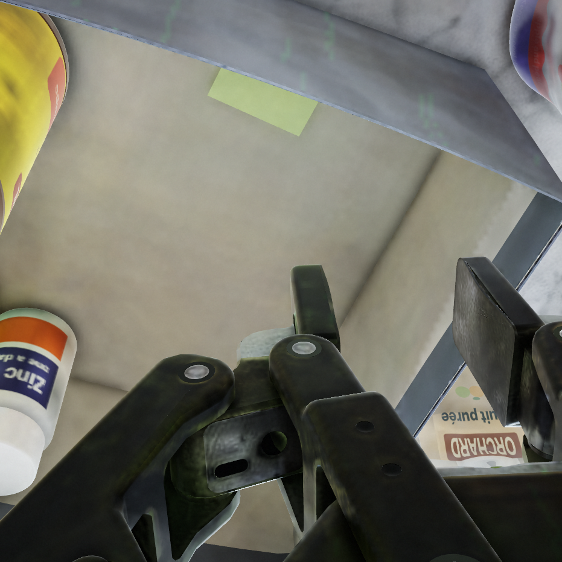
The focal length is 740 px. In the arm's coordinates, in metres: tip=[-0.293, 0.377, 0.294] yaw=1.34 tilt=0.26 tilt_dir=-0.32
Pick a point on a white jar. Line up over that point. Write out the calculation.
White jar: at (29, 378)
Spot straight below the gripper: (316, 16)
Gap right in the image ≈ -0.151 m
Gap up in the image ≈ -0.167 m
Image right, in the arm's axes = (cos(yaw), sin(yaw)) = (cos(1.34), sin(1.34)) = (0.229, 0.973)
Image up, in the arm's axes = (-sin(yaw), cos(yaw)) = (-0.973, 0.229)
Move = gap right · image right + gap up · image up = -0.151 · (0.229, 0.973) + (-0.167) · (-0.973, 0.229) = (0.128, -0.185) m
New position = tip + move = (-0.293, 0.377) + (0.128, -0.185) = (-0.165, 0.192) m
Distance to move = √(0.128² + (-0.185)²) = 0.225 m
Lined up before the move (within 0.02 m)? 0.225 ≥ 0.02, so no
